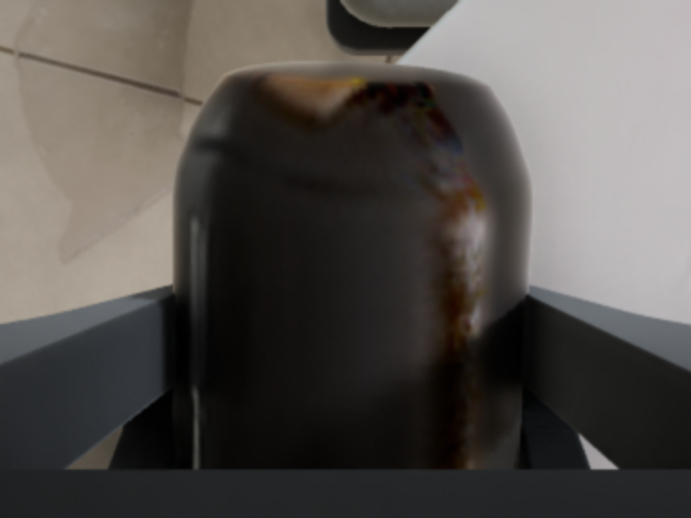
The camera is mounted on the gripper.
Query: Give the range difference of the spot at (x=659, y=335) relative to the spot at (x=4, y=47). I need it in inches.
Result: -34.0 inches
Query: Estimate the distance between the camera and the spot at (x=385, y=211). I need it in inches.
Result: 4.0 inches
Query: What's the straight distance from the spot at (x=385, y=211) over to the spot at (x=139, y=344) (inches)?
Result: 1.0 inches
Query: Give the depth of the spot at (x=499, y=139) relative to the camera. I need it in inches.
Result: 4.3 inches
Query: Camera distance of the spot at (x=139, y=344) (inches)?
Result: 4.0 inches
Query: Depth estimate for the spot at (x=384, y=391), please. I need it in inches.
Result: 4.1 inches
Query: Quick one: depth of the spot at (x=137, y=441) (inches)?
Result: 4.6 inches
